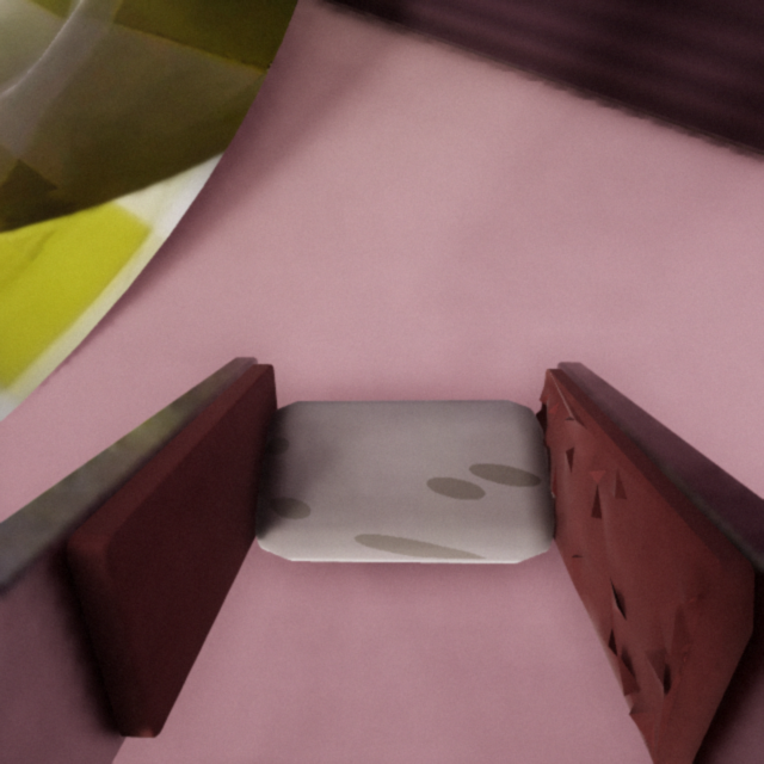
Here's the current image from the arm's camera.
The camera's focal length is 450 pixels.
The real-world width of the speckled grey eraser at (393,455) is close to 2 centimeters.
The estimated length of the speckled grey eraser at (393,455) is 4 centimeters.
